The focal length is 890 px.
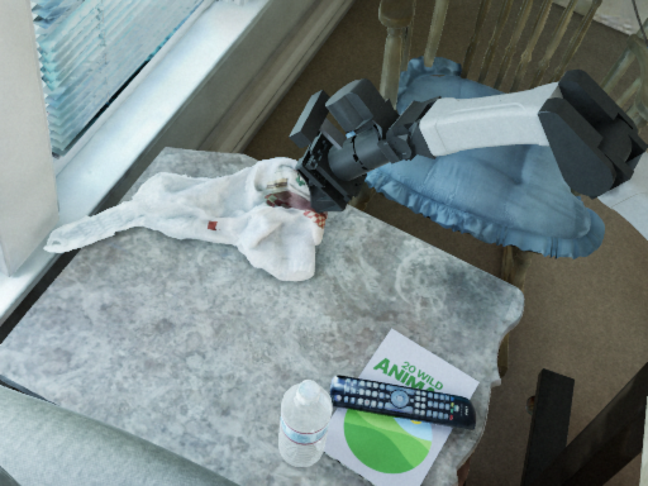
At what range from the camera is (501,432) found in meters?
1.938

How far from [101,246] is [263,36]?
0.881m

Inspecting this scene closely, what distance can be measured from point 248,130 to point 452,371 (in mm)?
1090

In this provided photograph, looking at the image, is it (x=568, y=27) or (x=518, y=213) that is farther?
(x=568, y=27)

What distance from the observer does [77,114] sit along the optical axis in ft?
4.401

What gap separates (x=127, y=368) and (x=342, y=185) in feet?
1.326

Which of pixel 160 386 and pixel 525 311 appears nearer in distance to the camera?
pixel 160 386

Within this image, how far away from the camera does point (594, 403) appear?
2015 millimetres

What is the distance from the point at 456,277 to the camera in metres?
1.442

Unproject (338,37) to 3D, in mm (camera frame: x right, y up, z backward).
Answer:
(42, 591, -2572)

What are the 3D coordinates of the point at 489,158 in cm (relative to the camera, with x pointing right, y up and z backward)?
(32.2, 16.4, -174.2)

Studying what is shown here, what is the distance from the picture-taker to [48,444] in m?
1.041

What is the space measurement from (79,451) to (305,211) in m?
0.523

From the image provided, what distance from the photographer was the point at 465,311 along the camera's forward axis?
1.407 meters

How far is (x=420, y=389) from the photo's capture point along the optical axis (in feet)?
4.228

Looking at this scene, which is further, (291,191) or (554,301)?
(554,301)

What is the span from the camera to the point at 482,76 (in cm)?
189.0

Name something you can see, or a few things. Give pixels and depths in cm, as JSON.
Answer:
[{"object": "clear plastic water bottle", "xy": [300, 433], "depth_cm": 110.9}, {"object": "white tea towel", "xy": [196, 208], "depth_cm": 137.9}, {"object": "black remote control", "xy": [391, 399], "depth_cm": 126.6}]
